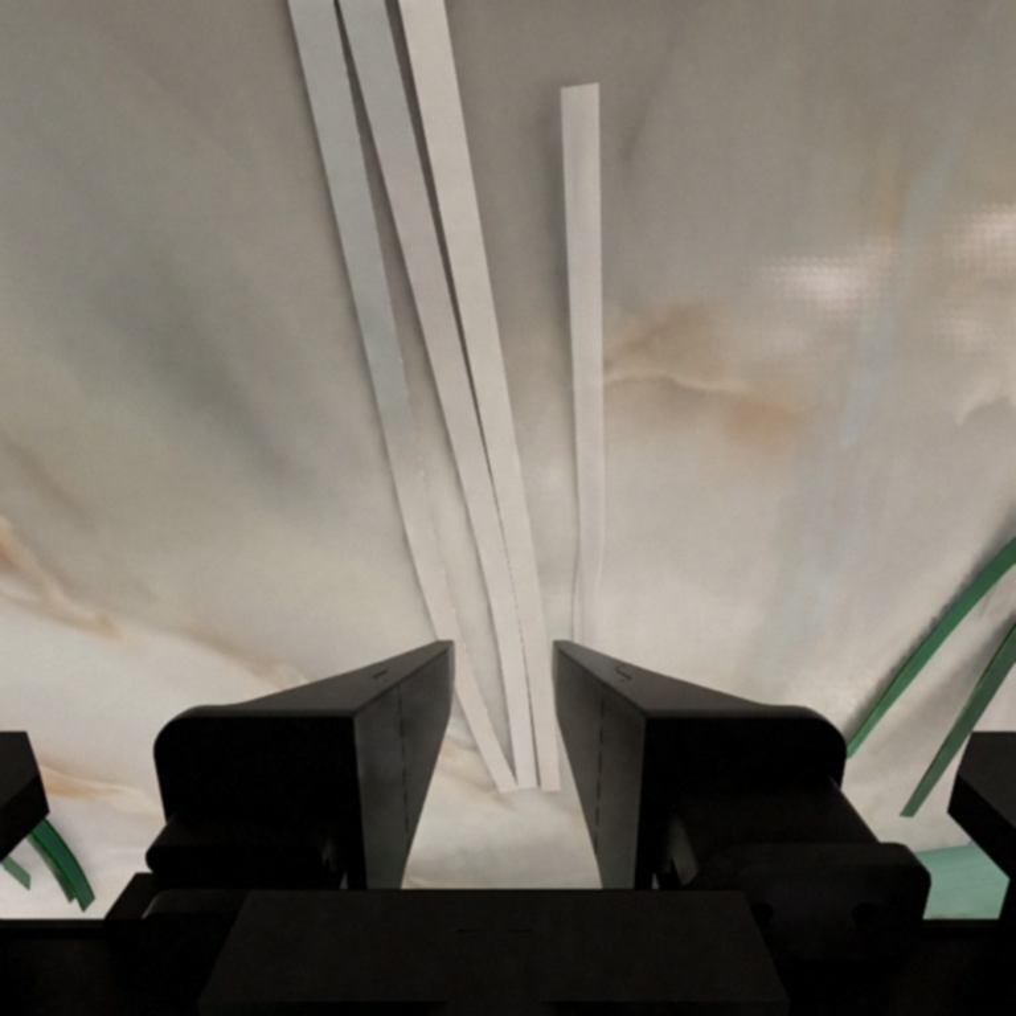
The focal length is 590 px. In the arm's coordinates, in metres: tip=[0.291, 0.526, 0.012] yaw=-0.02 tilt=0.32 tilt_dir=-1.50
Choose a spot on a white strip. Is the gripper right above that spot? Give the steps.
White strip: at (461, 216)
Going straight down, the gripper lands at: (499, 524)
Gap right in the picture ≈ -0.010 m
Gap up in the picture ≈ 0.098 m
Picture right, in the arm's axes = (cos(yaw), sin(yaw)) = (cos(-0.02), sin(-0.02)) = (1.000, -0.020)
Picture up, in the arm's axes = (-sin(yaw), cos(yaw)) = (0.020, 1.000)
Move = gap right × picture right + gap up × picture up = -0.010 × (1.000, -0.020) + 0.098 × (0.020, 1.000) = (-0.008, 0.098) m
New position = tip + move = (0.291, 0.526) + (-0.008, 0.098) = (0.283, 0.624) m
Length of the move = √((-0.008)² + 0.098²) = 0.098 m
Lined up (within 0.02 m)? 0.098 ≥ 0.02, so no
